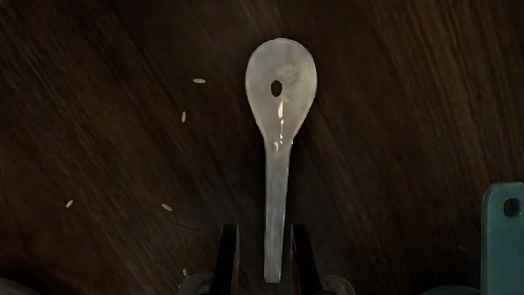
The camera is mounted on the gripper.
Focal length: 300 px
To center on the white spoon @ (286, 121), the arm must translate right.
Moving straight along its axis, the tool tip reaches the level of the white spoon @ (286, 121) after forty-eight millimetres.
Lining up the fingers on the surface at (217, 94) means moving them twenty-six millimetres left and fifty-three millimetres up.
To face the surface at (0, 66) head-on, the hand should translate one hundred forty millimetres left and sixty-seven millimetres up.
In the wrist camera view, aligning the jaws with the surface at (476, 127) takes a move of one hundred eighteen millimetres right and thirty-five millimetres up.
